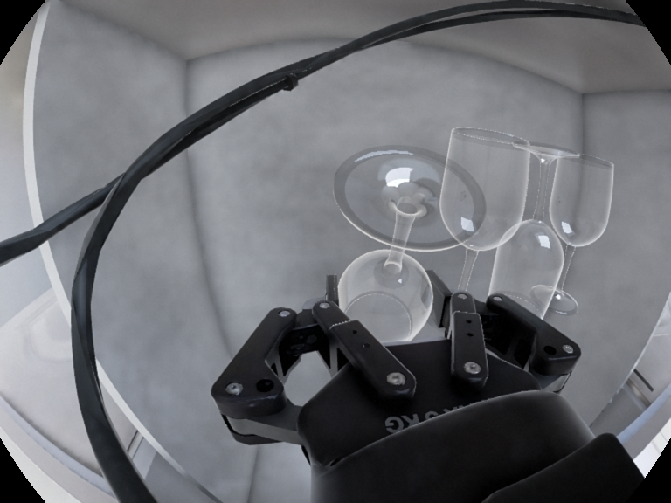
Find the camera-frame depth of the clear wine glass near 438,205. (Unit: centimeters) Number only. 8.7
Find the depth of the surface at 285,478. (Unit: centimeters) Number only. 22.3
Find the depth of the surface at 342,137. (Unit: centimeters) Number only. 16.3
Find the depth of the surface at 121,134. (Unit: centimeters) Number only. 9.2
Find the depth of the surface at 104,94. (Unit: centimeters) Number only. 7.3
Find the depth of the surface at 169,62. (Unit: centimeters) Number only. 11.8
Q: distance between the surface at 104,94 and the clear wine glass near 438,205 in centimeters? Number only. 15.4
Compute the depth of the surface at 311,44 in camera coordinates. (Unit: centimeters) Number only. 13.9
